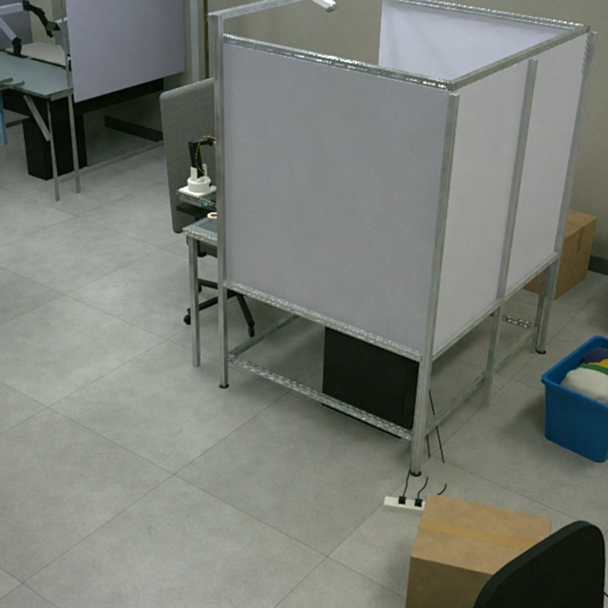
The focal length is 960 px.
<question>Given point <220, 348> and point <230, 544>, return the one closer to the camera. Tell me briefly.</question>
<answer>Point <230, 544>, by the look of it.</answer>
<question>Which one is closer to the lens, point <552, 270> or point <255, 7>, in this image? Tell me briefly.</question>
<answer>The closer one is point <255, 7>.</answer>
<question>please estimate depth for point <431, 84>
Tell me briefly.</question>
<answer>I'd say 3.41 meters.</answer>
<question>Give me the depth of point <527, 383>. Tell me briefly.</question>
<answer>4.78 meters or so.</answer>
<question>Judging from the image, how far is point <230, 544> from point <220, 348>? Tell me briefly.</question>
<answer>1.13 meters or so.</answer>
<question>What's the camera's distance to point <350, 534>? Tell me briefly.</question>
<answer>The camera is 3.78 meters from point <350, 534>.</answer>
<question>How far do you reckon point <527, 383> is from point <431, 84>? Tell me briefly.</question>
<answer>The distance is about 1.93 meters.</answer>
